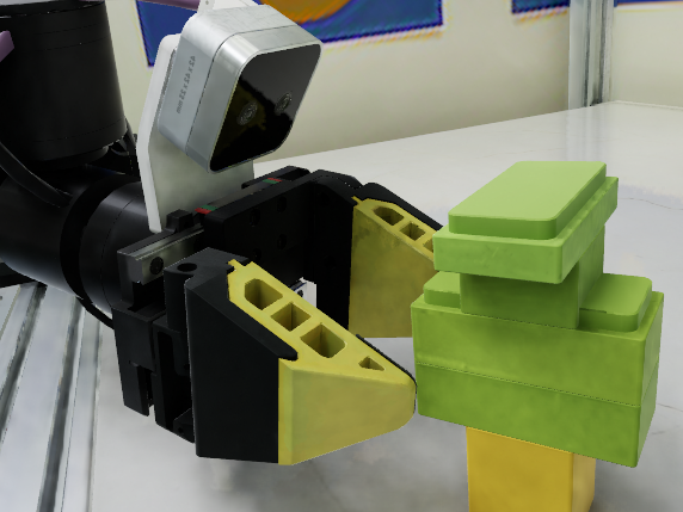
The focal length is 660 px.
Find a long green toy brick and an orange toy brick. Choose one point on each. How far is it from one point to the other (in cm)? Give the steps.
Long green toy brick: pixel (602, 339), depth ≈ 16.9 cm
Orange toy brick: pixel (530, 491), depth ≈ 19.8 cm
Gap in the image plane ≈ 4.9 cm
Depth gap = 19.8 - 16.9 = 2.9 cm
Total distance = √(gap in the image plane² + depth gap²) = √(4.9² + 2.9²) = 5.7 cm
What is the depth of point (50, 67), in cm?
23.7
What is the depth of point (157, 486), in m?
0.256
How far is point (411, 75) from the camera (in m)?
0.948
